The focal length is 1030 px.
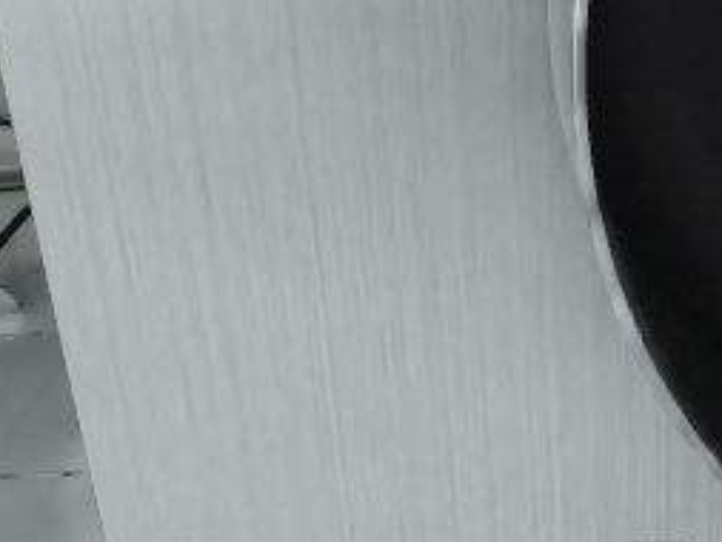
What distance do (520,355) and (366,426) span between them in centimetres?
5.0

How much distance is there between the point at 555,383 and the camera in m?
0.291

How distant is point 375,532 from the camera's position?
1.037 ft

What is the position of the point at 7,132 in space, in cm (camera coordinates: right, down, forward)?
(-42.7, -16.8, 125.2)

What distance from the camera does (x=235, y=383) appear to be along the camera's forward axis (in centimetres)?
30.1

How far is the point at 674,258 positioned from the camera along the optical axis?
0.254m

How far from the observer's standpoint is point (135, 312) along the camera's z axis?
0.295m

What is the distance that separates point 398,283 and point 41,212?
0.329 ft

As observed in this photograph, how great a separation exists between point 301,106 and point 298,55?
13mm

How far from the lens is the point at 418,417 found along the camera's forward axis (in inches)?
11.80

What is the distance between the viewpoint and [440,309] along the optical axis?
28.6 centimetres

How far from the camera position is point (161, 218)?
11.14 inches

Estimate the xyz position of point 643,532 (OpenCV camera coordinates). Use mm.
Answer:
(85, 78, 308)

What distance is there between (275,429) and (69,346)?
64 millimetres

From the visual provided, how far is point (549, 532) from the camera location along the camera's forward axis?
12.23 inches

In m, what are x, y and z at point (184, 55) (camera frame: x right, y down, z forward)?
(-0.046, -0.056, 0.265)
